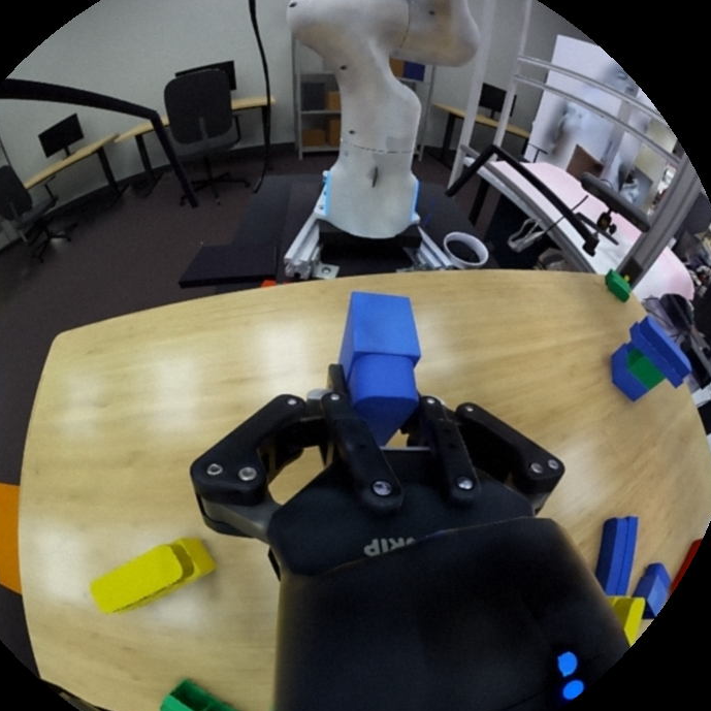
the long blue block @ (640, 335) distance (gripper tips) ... 394 mm.
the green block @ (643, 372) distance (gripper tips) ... 435 mm.
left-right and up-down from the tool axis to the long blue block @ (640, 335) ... Right 389 mm, up 28 mm.
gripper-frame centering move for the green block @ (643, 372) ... Right 431 mm, down 23 mm.
